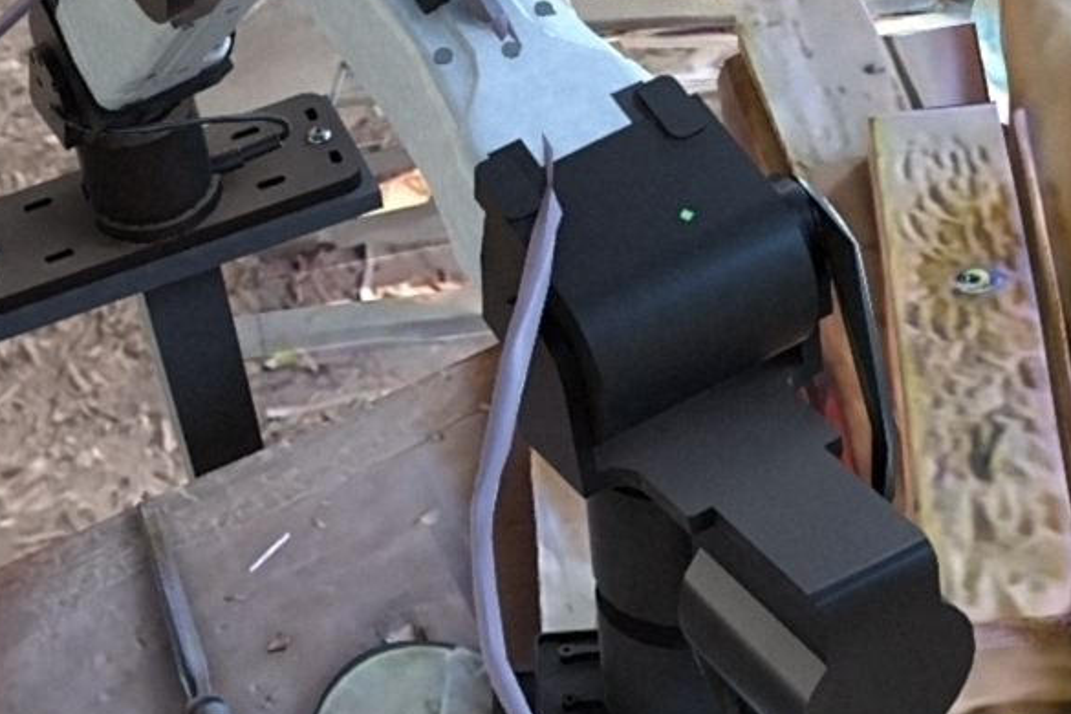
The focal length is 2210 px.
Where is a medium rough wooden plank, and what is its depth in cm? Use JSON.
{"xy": [967, 319], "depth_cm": 91.3}
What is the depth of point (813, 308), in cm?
58.9
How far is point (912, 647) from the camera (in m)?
0.577
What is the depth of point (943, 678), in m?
0.592
